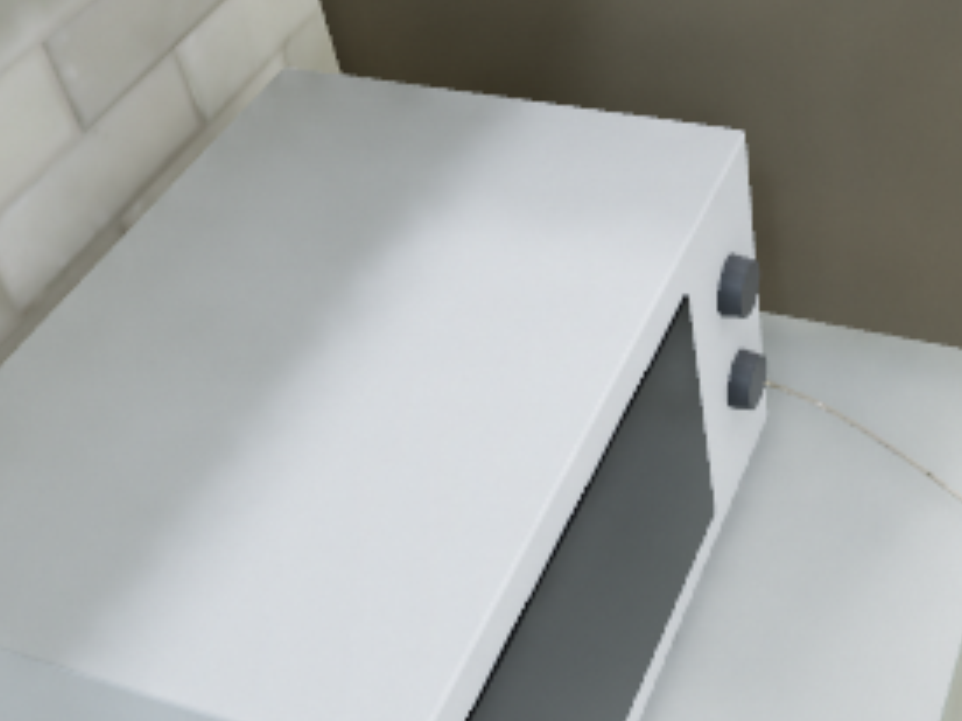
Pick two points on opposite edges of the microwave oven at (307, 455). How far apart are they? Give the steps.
Actual size ≈ 43.7 cm
Opposite edges: (28, 337), (682, 613)
Apparent size = √((682 - 28)² + (613 - 337)²) = 710 px
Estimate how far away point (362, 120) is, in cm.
99.5
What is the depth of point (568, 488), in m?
0.750
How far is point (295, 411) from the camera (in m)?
0.794
